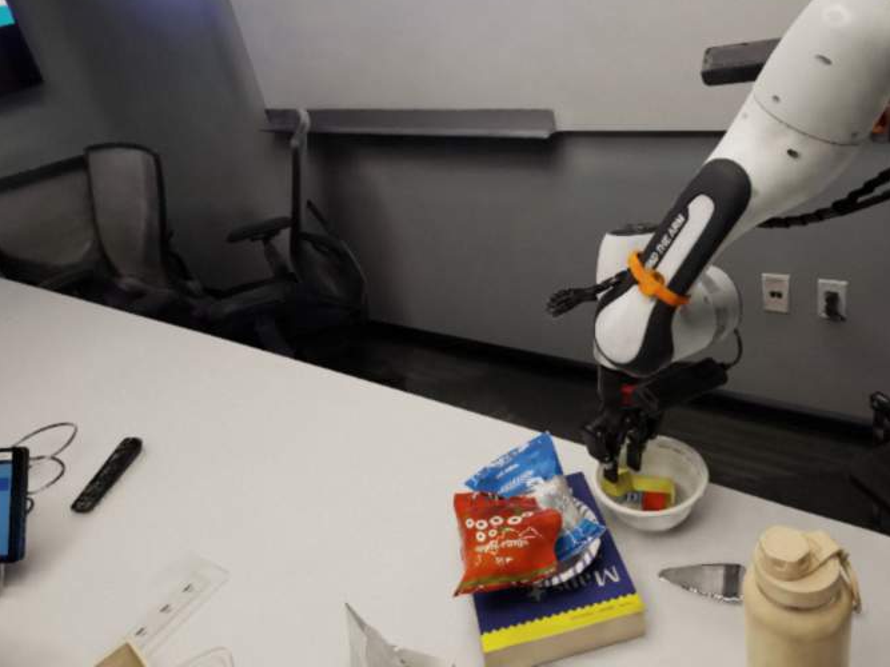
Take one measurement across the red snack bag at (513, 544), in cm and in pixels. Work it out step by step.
Real span ≈ 11.3 cm
Edges: (461, 544), (554, 544)
Span in pixels = 554 − 461 = 93 px
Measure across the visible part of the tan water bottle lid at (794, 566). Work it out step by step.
Real span ≈ 8.4 cm
Edges: (754, 566), (850, 566)
Span in pixels = 850 − 754 = 96 px
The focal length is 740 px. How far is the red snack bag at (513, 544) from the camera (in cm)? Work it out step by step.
Depth = focal length × real span ÷ span in pixels = 740 × 11.3 ÷ 93 = 89.9 cm
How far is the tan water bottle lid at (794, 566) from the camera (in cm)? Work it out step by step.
Depth = focal length × real span ÷ span in pixels = 740 × 8.4 ÷ 96 = 64.8 cm
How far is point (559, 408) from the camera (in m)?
2.514
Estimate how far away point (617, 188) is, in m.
2.180
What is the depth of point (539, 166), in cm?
230.0
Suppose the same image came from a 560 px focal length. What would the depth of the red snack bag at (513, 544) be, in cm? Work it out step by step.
Depth = focal length × real span ÷ span in pixels = 560 × 11.3 ÷ 93 = 68.0 cm
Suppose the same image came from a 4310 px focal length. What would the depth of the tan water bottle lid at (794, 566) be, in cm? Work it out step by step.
Depth = focal length × real span ÷ span in pixels = 4310 × 8.4 ÷ 96 = 377.1 cm
